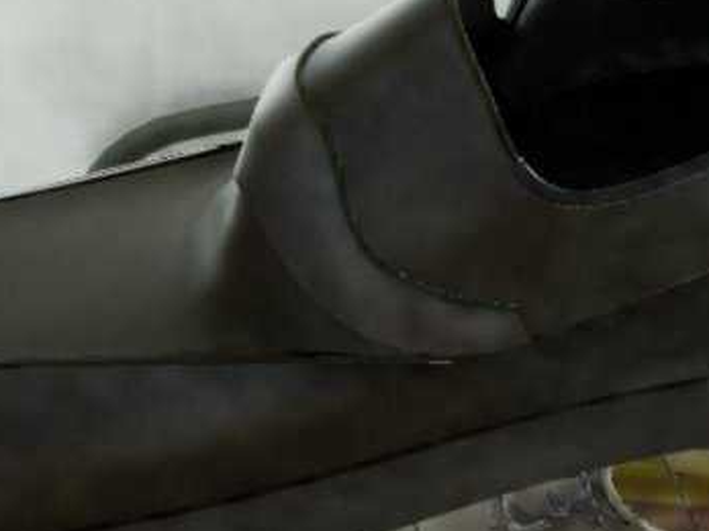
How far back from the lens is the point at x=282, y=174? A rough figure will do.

I'd say 6 inches.

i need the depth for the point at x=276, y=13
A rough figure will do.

The point at x=276, y=13 sits about 14 inches away.

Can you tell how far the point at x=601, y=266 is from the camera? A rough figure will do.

Looks like 6 inches.

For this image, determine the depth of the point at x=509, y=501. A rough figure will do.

16 inches from the camera.

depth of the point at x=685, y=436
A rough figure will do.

Somewhere near 7 inches.

